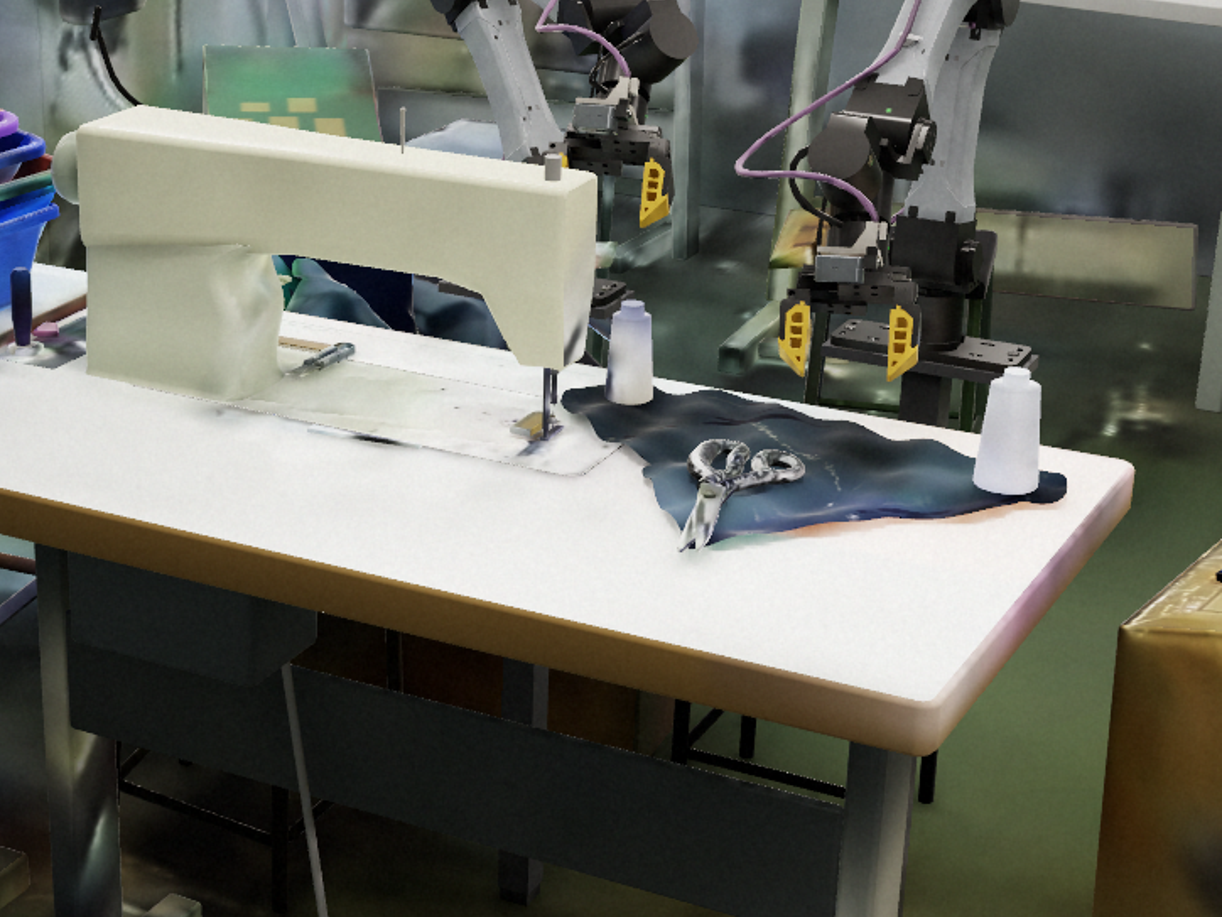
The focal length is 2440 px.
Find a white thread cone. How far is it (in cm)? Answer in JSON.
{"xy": [1020, 401], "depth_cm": 218.6}
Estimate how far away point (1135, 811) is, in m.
2.633
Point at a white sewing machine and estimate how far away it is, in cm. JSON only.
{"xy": [179, 274], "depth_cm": 246.7}
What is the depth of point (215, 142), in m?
2.406
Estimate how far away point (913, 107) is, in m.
2.269
